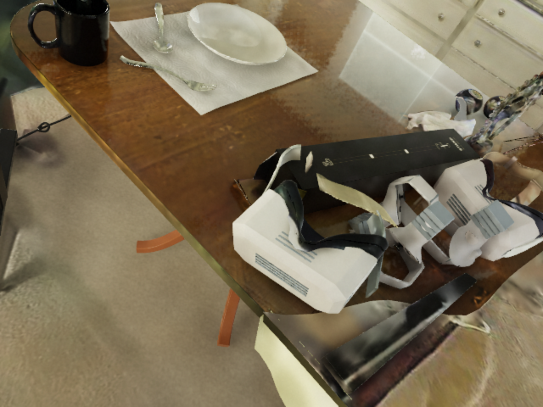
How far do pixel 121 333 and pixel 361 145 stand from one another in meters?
0.926

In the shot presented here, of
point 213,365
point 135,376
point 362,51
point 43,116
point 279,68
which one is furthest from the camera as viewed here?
point 43,116

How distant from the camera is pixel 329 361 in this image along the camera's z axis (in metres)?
0.504

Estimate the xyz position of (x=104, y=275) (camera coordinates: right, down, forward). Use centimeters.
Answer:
(-53.3, 22.9, 130.9)

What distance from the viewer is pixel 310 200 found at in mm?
631

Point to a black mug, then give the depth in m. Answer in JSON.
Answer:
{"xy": [77, 34], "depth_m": 0.654}

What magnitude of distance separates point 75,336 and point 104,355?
0.337 feet

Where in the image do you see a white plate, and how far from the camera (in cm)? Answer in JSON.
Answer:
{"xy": [245, 43], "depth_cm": 90.5}

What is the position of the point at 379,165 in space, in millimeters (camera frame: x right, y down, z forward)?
(182, -63, 689)

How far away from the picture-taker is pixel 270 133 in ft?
2.486

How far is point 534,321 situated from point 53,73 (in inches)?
35.24

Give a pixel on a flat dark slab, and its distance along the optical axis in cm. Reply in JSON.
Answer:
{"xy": [375, 351], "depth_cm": 53.3}

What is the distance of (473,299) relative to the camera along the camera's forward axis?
2.188ft

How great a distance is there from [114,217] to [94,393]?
58.1 cm

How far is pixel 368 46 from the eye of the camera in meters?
1.119

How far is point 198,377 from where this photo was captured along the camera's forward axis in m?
1.212

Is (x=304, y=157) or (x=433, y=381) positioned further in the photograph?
(x=304, y=157)

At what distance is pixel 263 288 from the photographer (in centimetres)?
55.4

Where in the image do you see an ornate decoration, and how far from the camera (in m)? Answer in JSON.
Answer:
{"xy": [479, 147], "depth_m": 0.923}

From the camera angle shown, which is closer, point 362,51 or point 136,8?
point 136,8

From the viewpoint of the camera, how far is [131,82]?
72.0 centimetres
